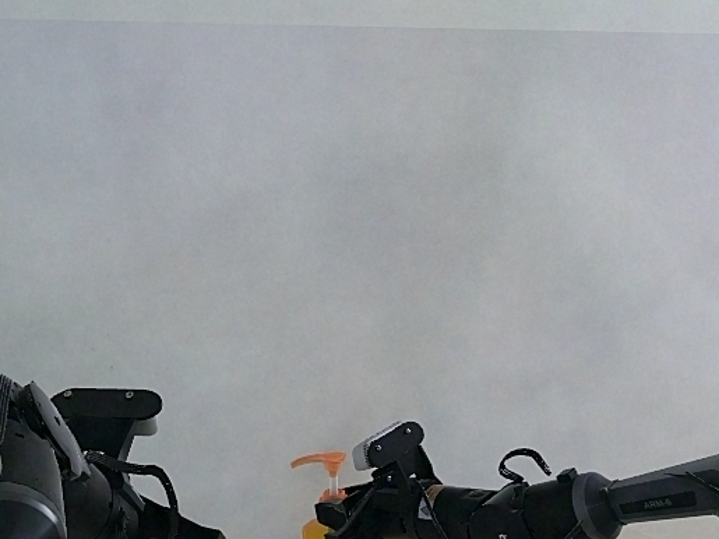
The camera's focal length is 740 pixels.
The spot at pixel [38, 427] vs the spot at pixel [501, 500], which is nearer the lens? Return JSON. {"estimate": "spot at pixel [38, 427]"}
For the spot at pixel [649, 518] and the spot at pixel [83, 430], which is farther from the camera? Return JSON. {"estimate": "spot at pixel [649, 518]"}
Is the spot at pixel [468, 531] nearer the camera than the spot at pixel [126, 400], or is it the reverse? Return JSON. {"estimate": "spot at pixel [126, 400]"}
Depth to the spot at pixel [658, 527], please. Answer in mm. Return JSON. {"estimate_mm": 1203}
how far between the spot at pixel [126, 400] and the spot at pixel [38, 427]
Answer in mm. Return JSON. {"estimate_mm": 147}
